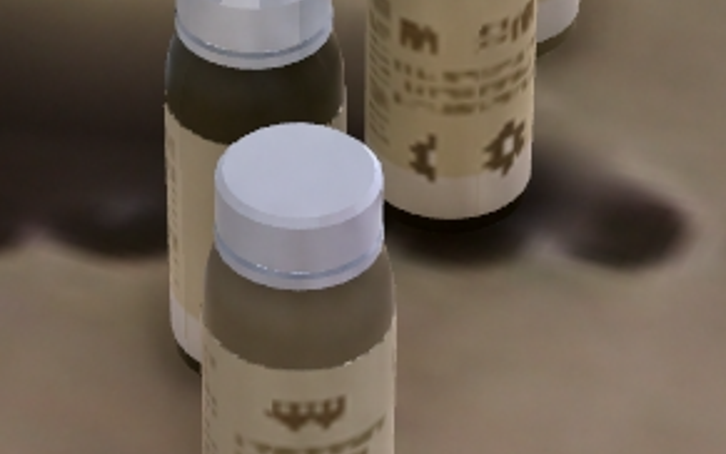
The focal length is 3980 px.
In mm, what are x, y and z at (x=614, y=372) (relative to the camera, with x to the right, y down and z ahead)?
(56, 33, 886)

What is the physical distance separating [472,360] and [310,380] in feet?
0.369

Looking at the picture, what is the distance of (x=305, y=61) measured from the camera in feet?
2.725

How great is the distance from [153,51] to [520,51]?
119 millimetres

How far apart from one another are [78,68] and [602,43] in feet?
0.424

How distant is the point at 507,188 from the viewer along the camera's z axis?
91.9cm

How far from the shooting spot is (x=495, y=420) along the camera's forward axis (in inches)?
34.39

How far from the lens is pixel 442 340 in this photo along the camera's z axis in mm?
894

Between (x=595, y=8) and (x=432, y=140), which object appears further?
(x=595, y=8)

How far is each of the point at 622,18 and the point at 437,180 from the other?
10.2 centimetres

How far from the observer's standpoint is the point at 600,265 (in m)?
0.915

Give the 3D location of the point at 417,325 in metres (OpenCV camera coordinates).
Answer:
(0.012, 0.022, 0.898)

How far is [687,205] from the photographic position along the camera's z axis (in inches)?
36.73

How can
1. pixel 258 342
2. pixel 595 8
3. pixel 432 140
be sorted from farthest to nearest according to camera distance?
pixel 595 8 → pixel 432 140 → pixel 258 342

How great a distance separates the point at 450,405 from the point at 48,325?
0.307 ft

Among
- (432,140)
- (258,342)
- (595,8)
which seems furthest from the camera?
(595,8)

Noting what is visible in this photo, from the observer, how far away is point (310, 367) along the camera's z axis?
0.781m

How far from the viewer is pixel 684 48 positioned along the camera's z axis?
0.981 meters

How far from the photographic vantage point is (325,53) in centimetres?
83.5

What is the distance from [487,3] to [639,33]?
113mm

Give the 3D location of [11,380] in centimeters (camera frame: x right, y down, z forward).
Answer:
(-7.8, 3.4, 88.2)
